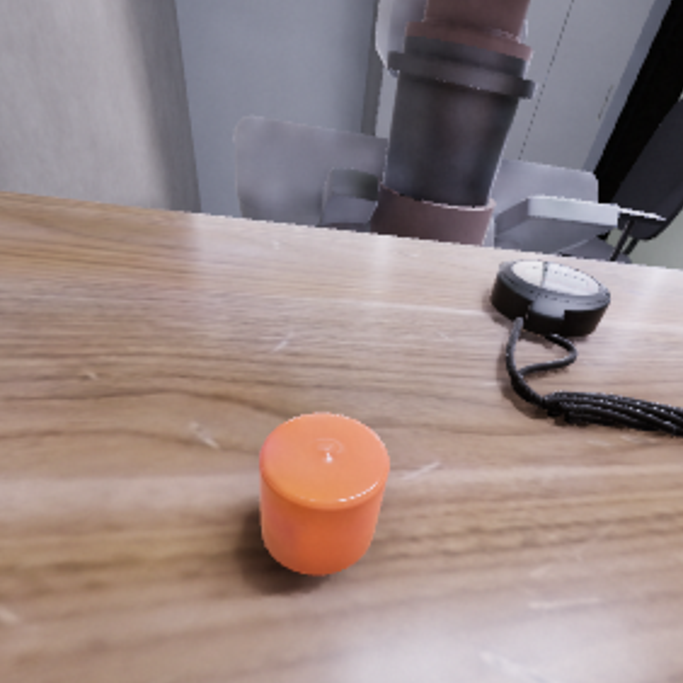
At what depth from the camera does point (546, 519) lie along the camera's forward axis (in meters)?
0.093

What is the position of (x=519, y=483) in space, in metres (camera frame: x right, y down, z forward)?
(0.054, 0.044, 0.104)

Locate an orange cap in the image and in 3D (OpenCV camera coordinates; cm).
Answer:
(328, 517), at (-0.1, 3.4, 6.7)

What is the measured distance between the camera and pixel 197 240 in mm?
240

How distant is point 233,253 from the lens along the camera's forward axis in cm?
23.1

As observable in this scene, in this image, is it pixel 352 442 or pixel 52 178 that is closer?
pixel 352 442

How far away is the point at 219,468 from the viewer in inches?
4.01

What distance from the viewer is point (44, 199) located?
0.867ft

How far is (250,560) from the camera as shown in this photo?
0.262ft

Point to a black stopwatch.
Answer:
[517, 289]

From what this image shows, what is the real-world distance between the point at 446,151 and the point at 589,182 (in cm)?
29.5

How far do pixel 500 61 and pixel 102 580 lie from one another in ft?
1.656

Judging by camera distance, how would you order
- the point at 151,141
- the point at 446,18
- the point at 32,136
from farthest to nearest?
the point at 151,141 > the point at 32,136 > the point at 446,18

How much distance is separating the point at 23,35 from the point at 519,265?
1255 millimetres

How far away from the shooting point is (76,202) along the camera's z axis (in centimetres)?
26.8

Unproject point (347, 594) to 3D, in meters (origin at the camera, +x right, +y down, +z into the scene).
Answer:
(0.002, 0.055, 0.074)

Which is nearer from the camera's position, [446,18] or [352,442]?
[352,442]

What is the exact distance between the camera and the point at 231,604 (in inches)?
2.82

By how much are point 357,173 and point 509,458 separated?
424 millimetres
